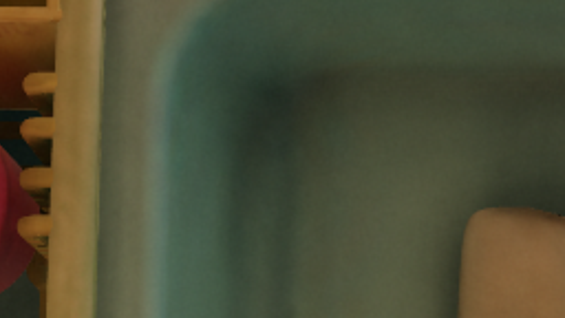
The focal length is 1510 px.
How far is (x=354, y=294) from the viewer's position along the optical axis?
1.042 ft

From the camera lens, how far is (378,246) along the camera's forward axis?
31.9 centimetres

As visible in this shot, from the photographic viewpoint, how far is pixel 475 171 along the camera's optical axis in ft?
1.048

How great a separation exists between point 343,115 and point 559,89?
4.7 cm

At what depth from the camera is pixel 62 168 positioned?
0.262m

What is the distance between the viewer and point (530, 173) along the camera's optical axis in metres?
0.318

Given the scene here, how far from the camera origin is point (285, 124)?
0.325 metres

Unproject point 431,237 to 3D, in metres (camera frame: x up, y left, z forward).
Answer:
(-0.017, -0.031, 0.318)

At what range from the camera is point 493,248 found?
30.1 cm

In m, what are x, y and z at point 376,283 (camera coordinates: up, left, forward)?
(-0.026, -0.020, 0.318)

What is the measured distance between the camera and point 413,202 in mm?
320

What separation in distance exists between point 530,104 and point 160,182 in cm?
9.3

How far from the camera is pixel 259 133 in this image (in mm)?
321

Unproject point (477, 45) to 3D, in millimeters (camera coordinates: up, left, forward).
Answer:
(23, -39, 304)
